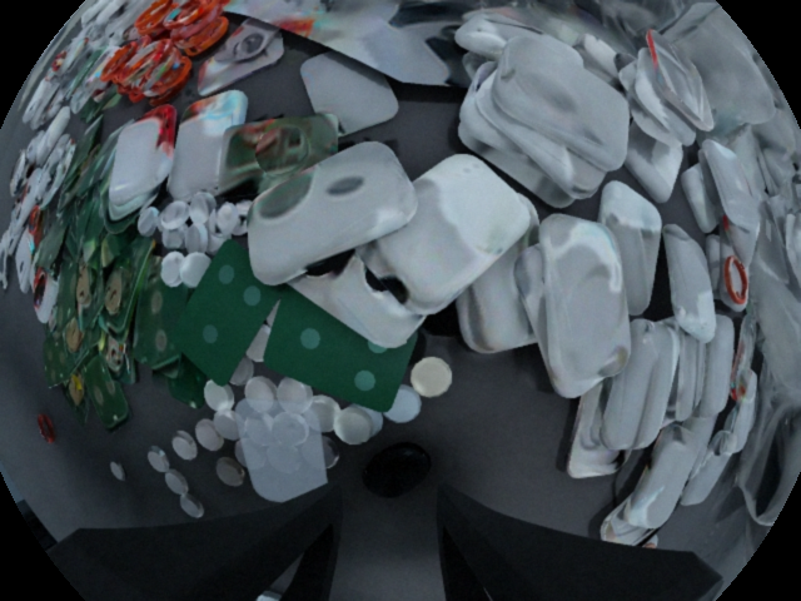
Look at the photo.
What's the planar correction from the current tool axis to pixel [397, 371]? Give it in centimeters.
Right 0.2 centimeters, up 4.0 centimeters
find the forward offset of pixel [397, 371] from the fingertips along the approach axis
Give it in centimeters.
Approximately 1.3 centimeters
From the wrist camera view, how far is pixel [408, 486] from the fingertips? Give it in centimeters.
Approximately 1.5 centimeters
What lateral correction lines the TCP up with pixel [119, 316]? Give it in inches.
Left 4.5 inches
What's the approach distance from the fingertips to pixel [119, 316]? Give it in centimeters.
Approximately 0.7 centimeters
